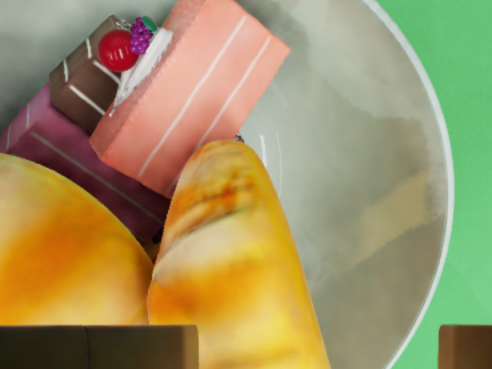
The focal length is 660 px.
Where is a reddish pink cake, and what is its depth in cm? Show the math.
Position in the image: (163, 91)
Opposite edges: (105, 162), (237, 4)
Apparent size = sqrt((237 - 105)**2 + (162 - 4)**2) = 206 px
Actual size ~ 6.4 cm
Distance = focal length * actual size / apparent size = 660 * 6.4 / 206 = 20.5 cm
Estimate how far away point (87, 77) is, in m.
0.218
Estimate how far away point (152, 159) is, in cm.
20.8
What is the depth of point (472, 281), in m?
0.367
